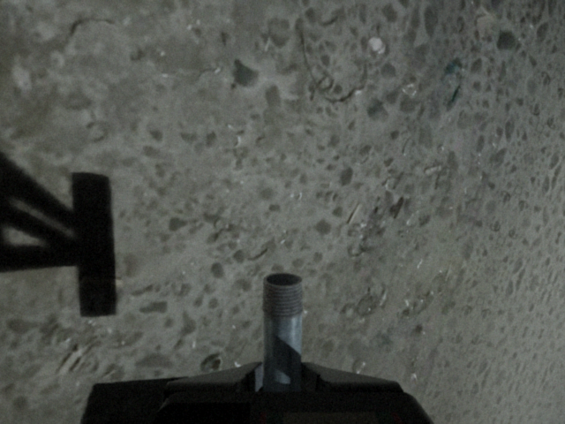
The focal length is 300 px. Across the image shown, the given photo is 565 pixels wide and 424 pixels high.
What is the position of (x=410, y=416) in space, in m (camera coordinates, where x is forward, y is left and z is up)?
(0.072, -0.031, -0.050)

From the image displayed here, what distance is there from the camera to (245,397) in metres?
0.08

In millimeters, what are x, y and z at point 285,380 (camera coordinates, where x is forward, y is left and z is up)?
(144, -1, -82)

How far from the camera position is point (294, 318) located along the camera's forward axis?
0.14 m

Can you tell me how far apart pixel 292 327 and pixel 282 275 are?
0.03 m

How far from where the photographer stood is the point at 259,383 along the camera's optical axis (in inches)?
5.07

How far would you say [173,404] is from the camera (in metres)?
0.08

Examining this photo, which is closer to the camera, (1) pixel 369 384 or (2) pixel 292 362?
(1) pixel 369 384

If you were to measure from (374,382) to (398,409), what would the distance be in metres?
0.01

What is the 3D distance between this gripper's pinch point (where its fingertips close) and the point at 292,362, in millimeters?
18

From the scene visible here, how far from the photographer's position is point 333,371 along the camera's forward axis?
0.11 metres

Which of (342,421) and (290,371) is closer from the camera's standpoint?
(342,421)

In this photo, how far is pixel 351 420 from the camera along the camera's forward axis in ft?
0.23

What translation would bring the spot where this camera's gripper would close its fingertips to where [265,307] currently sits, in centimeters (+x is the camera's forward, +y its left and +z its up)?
(-1.2, 0.8, 3.9)

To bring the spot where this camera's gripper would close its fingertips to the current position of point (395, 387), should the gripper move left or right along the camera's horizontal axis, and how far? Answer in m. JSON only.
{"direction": "right", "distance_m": 0.032}

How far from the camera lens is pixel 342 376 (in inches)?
3.85

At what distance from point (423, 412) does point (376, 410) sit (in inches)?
0.47

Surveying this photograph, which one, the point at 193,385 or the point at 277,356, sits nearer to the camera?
the point at 193,385

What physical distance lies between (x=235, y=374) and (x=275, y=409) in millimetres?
33

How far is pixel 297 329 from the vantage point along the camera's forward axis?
0.14 m

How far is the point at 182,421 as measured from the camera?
0.08 metres

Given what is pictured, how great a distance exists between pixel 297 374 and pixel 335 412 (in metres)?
0.08

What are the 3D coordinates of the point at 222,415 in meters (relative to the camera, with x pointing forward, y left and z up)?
(0.077, 0.016, -0.053)
